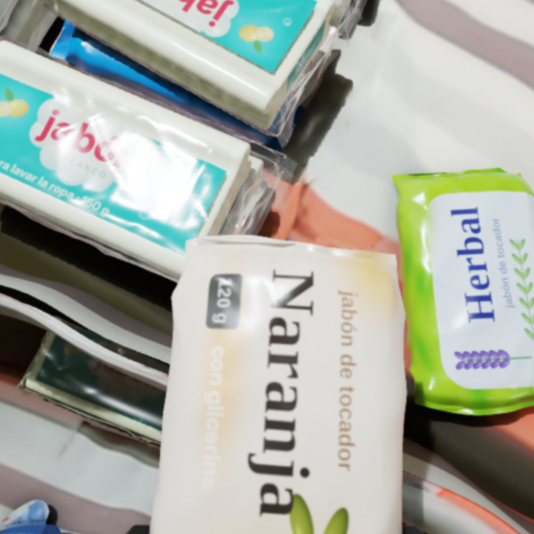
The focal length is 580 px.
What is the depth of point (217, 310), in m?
0.14
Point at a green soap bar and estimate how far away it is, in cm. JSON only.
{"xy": [472, 351], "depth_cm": 22.9}
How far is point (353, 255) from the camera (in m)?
0.15
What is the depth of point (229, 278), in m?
0.14
